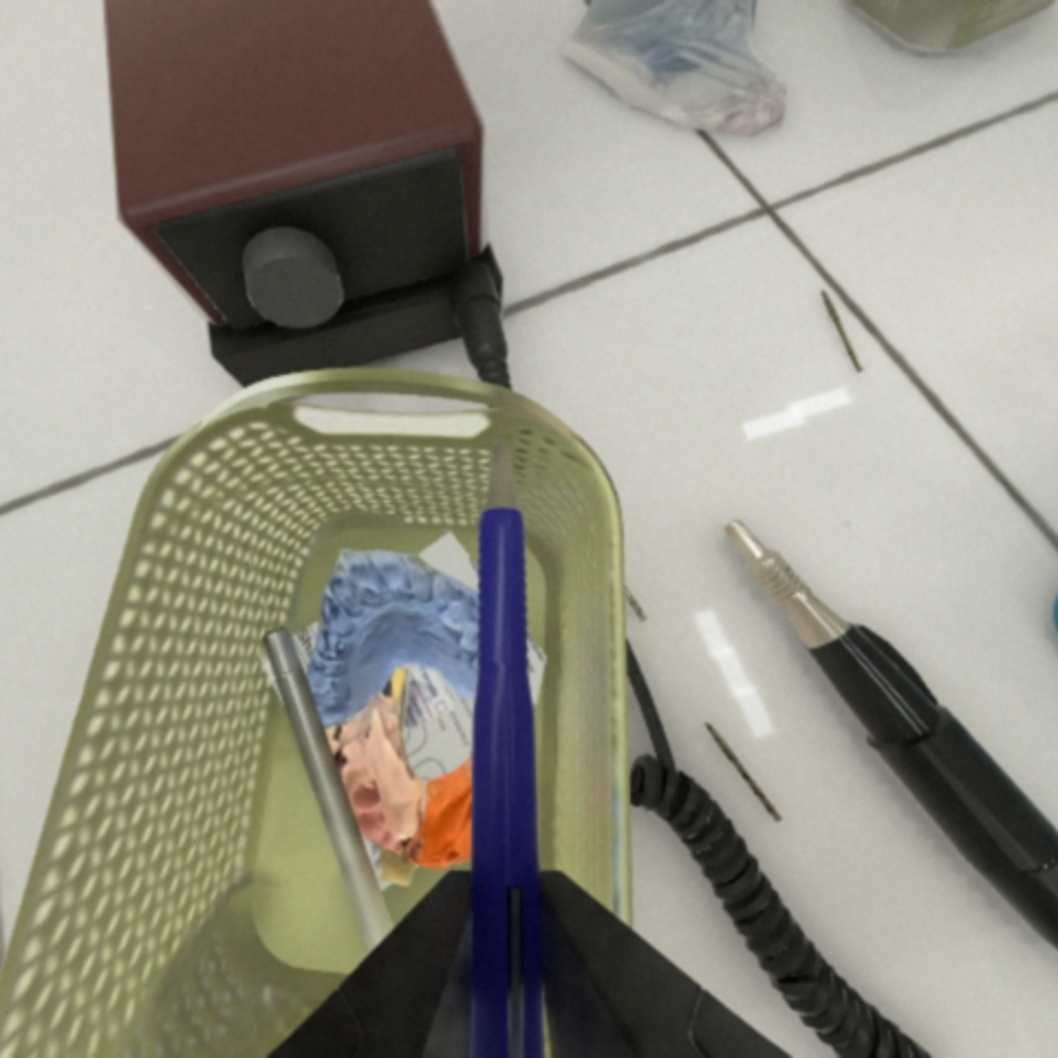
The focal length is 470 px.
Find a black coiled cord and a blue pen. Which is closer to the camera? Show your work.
Black coiled cord: pixel (832, 1012), depth ~ 14.1 cm
Blue pen: pixel (503, 768), depth ~ 7.6 cm
Comparison: 7.6 < 14.1
Answer: blue pen
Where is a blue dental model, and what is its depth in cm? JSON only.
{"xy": [360, 627], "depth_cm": 16.3}
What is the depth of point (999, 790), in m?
0.15
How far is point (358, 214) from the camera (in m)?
0.17
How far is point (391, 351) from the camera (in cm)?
23.0
